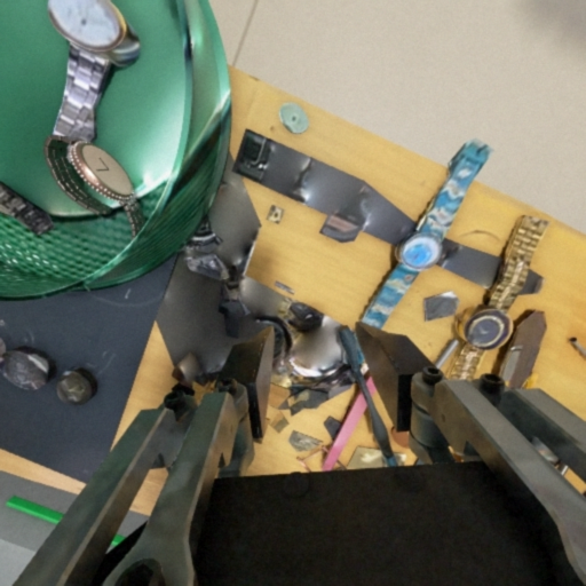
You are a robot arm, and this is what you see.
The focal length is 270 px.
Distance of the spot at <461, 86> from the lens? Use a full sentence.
In camera coordinates, the spot at <461, 86> has a depth of 0.389 metres.
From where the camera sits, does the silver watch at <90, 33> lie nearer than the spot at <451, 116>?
Yep
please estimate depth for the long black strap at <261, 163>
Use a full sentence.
In camera coordinates, the long black strap at <261, 163> has a depth of 0.191 metres.
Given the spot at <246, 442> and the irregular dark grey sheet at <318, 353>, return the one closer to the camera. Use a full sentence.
Checking the spot at <246, 442> against the irregular dark grey sheet at <318, 353>, the one with less depth is the spot at <246, 442>.
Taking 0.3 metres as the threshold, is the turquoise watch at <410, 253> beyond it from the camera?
Nope
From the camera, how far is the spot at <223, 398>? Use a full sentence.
The distance between the lens and the spot at <223, 398> is 0.060 metres.
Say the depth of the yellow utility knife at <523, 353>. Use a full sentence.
The distance between the lens and the yellow utility knife at <523, 353> is 0.216 metres.
